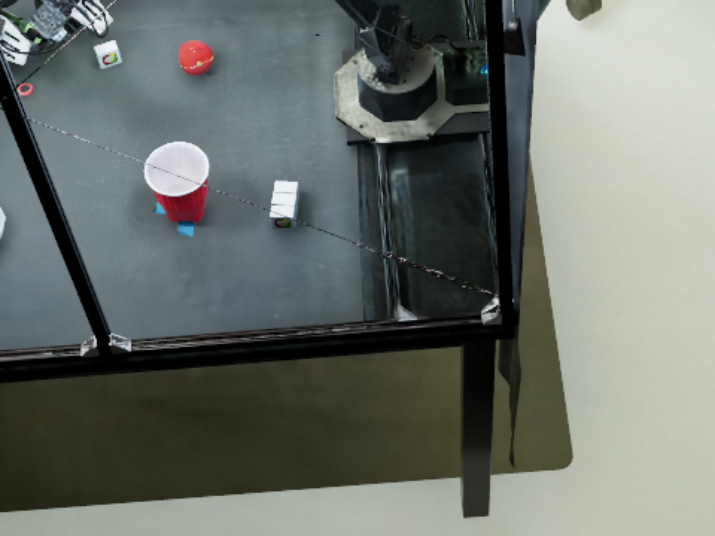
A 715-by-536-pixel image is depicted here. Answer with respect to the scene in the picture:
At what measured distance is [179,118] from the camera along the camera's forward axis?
2.676 metres

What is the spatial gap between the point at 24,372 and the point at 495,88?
91.5 cm

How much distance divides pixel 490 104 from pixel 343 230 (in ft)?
2.010

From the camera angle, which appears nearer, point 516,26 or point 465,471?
point 516,26

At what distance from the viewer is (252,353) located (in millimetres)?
2451

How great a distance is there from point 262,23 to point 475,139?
17.12 inches

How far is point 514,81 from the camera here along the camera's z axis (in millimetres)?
2083

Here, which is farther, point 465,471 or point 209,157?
point 465,471

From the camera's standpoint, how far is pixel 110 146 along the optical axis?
2654 mm

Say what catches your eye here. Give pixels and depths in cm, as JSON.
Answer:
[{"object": "red plastic cup", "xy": [173, 192], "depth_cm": 258.9}, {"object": "red toy apple", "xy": [189, 48], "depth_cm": 267.6}]

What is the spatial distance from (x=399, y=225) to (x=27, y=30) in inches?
27.70

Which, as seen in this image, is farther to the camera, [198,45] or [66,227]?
[198,45]

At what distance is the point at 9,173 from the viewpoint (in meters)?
2.638

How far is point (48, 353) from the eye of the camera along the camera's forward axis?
244.7 centimetres

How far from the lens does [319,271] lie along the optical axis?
2.510 m

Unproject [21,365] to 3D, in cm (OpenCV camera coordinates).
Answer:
(-50.8, 14.8, 245.2)

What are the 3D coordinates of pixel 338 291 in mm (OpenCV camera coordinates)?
(-28, 35, 2490)

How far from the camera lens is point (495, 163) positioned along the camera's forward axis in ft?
6.830
